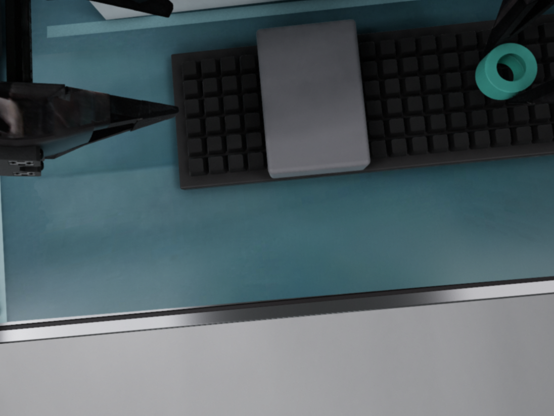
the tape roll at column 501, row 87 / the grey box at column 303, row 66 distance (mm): 166
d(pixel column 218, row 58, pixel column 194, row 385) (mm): 976
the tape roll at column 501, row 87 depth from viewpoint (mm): 325
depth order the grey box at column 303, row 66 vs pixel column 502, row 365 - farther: pixel column 502, row 365
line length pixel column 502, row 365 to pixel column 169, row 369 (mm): 913
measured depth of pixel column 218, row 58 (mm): 385
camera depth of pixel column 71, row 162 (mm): 399
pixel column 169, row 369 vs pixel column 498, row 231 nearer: pixel column 498, row 231
